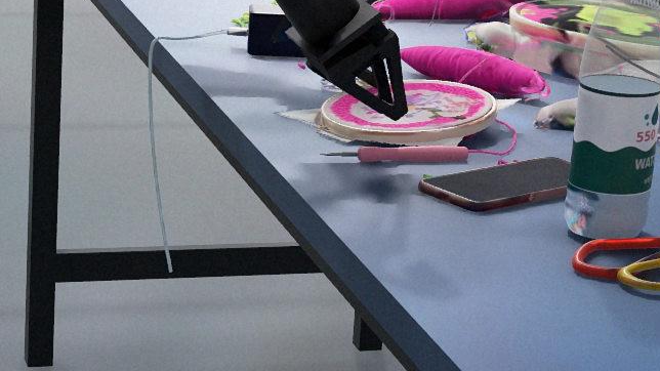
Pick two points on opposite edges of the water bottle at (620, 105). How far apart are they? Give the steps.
Physical span ≈ 6.4 cm
Edges: (577, 101), (659, 110)
Span in the image = √((659 - 577)² + (110 - 101)²) = 82 px
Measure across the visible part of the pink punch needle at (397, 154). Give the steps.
Physical span ≈ 13.4 cm
Edges: (319, 154), (468, 154)
Span in the image = 468 - 319 = 149 px
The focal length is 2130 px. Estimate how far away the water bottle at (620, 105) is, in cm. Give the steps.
Distance from the camera = focal length · physical span / span in the image = 2130 · 6.4 / 82 = 166.2 cm
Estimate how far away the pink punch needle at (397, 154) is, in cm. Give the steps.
Distance from the camera = focal length · physical span / span in the image = 2130 · 13.4 / 149 = 191.6 cm
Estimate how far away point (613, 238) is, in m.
1.662
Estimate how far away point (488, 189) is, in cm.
175.8
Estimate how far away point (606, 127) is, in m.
1.636
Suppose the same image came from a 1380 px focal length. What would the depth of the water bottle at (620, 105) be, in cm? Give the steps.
Distance from the camera = focal length · physical span / span in the image = 1380 · 6.4 / 82 = 107.7 cm
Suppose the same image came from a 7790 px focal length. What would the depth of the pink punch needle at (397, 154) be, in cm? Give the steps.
Distance from the camera = focal length · physical span / span in the image = 7790 · 13.4 / 149 = 700.6 cm
